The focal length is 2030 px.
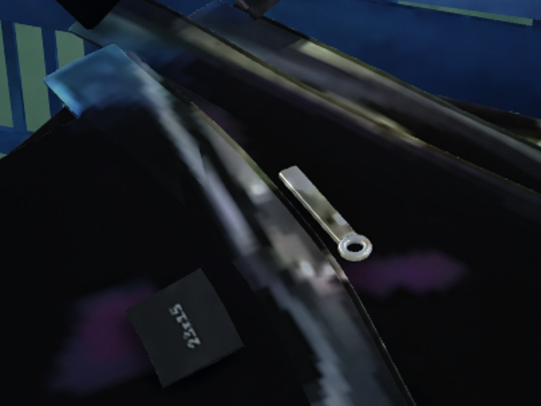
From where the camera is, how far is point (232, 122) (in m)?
0.658

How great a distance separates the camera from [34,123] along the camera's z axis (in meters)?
1.804

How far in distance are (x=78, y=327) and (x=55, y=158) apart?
7.4 centimetres

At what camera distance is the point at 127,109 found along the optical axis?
657 mm

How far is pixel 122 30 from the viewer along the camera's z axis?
69.3 centimetres

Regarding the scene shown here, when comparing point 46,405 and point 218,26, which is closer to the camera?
point 46,405

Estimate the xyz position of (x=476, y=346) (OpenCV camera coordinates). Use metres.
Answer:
(0.059, 0.041, 0.585)

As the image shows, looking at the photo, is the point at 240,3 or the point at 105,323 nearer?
the point at 105,323

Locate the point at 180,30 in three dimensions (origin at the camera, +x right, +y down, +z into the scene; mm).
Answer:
(-31, -59, 692)

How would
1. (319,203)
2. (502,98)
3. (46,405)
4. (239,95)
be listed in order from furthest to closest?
1. (502,98)
2. (239,95)
3. (319,203)
4. (46,405)

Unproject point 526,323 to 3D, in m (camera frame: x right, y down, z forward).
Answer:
(0.075, 0.035, 0.592)

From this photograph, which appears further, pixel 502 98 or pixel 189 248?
pixel 502 98

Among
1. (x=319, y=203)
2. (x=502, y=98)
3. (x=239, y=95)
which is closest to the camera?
(x=319, y=203)

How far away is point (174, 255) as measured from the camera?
24.02 inches

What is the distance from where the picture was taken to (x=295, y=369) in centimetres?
57.3

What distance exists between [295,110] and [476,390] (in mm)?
131

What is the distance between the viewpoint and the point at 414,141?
2.136 feet

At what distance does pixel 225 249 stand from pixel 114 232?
35 mm

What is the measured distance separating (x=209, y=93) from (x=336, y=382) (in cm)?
13.9

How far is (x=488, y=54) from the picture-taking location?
0.732 m

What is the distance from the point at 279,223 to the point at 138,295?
0.166 ft

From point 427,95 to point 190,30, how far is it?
85mm

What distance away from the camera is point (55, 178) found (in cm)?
63.6
